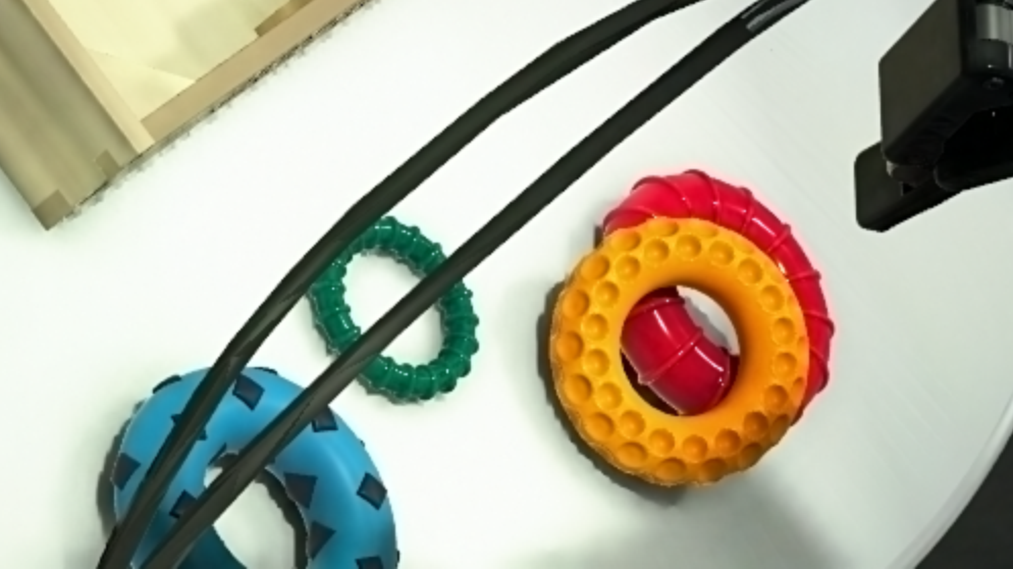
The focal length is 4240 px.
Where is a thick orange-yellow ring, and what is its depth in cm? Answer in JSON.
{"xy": [673, 249], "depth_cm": 138.6}
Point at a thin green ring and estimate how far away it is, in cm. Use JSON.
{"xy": [453, 300], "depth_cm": 136.9}
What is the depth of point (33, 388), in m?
1.261
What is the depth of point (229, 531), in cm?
128.1
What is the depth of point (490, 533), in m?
1.344
